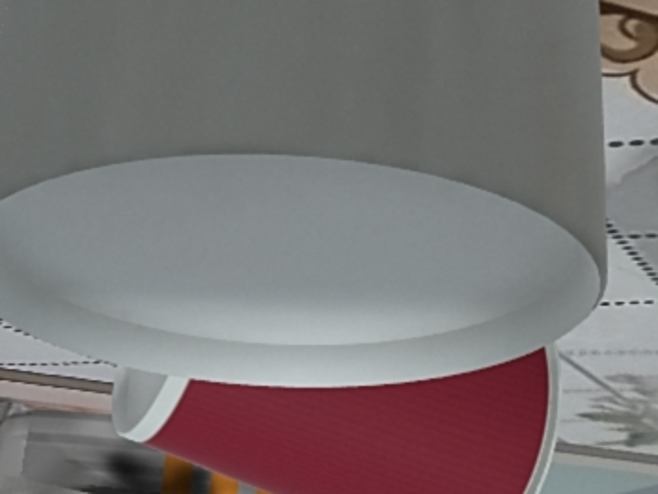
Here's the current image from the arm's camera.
Calculate the distance from point [358, 321] to point [565, 10]. Answer in m. -> 0.040
Calculate the distance from point [500, 69] to point [302, 245]. Answer in m. -> 0.025
Calculate the distance from point [280, 250] to point [122, 105]. Answer in m. -> 0.026
what's the gap in depth from point [122, 105] to point [358, 321]
Answer in m. -> 0.039
what is distance of point [302, 245] to the camera
Answer in m. -> 0.079
